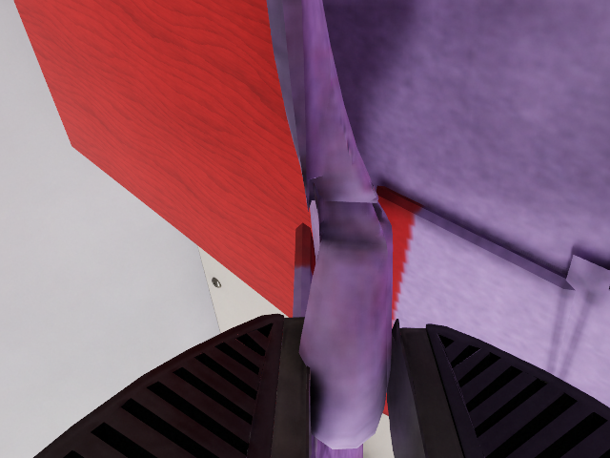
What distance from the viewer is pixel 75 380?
1.861ft

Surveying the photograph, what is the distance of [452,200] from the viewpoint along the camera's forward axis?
14.6 centimetres

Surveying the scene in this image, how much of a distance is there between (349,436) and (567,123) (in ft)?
0.23

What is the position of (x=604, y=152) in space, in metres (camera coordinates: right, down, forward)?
(0.057, -0.014, 0.110)

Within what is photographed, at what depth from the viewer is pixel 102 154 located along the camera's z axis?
0.32 meters

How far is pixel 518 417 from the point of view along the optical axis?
0.248ft

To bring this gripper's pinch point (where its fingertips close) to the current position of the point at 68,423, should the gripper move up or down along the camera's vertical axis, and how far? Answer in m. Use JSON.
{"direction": "down", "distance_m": 0.168}

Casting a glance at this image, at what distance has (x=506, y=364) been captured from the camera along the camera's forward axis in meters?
0.09

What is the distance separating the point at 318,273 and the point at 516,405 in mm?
33

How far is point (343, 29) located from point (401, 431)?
0.09m

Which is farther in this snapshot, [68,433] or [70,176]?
[70,176]

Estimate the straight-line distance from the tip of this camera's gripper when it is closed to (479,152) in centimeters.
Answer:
6.0

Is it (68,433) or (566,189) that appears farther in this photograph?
(566,189)

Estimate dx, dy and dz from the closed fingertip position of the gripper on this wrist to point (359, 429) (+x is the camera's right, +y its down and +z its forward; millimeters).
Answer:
(0, 6, -13)

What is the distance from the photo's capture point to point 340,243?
0.09m

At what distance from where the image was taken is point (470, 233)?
145 millimetres

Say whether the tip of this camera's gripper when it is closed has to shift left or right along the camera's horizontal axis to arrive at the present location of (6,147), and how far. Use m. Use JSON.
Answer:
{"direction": "left", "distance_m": 0.205}

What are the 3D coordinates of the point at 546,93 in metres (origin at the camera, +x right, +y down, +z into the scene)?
(0.046, -0.026, 0.111)

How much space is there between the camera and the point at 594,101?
0.347ft

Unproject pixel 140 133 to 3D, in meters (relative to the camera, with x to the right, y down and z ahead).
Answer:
(-0.074, -0.043, 0.268)

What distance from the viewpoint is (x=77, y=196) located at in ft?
1.51

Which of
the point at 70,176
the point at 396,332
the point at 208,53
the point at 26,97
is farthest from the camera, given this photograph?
the point at 70,176

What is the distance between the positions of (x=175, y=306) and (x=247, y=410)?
57.4 cm

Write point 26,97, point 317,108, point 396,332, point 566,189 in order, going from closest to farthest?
1. point 317,108
2. point 396,332
3. point 566,189
4. point 26,97

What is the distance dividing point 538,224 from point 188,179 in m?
0.17

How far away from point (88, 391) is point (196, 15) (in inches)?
19.67

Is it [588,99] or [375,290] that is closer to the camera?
[375,290]
